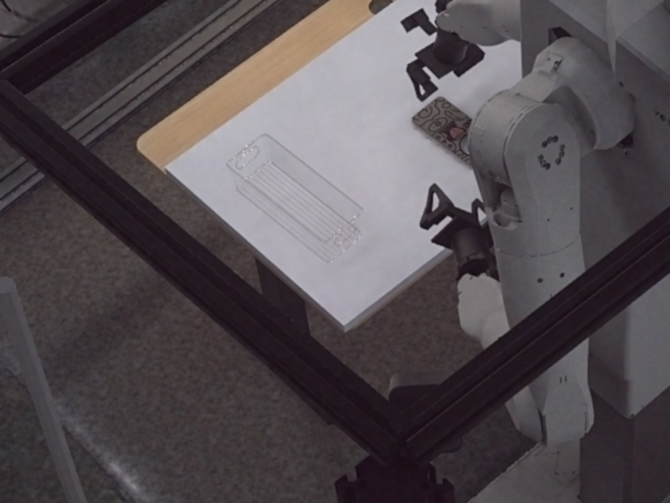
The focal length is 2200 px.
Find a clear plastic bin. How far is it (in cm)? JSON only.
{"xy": [317, 221], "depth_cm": 389.6}
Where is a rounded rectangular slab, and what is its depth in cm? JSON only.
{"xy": [441, 126], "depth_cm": 398.3}
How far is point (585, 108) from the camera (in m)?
2.81
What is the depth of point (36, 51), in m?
2.33
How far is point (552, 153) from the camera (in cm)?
280.4
